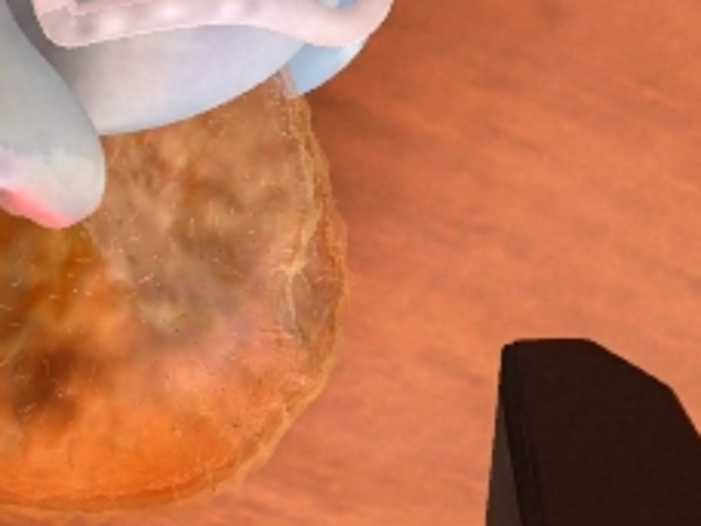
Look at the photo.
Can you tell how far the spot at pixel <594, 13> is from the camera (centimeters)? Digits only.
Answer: 18.5
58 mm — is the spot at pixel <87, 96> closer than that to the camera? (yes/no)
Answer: No.
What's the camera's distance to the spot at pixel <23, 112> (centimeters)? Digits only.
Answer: 12.4
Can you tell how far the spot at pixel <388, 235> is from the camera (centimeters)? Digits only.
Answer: 20.0
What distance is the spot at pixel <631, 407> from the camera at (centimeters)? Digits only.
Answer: 13.5
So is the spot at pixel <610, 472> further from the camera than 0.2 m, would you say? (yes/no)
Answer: No.
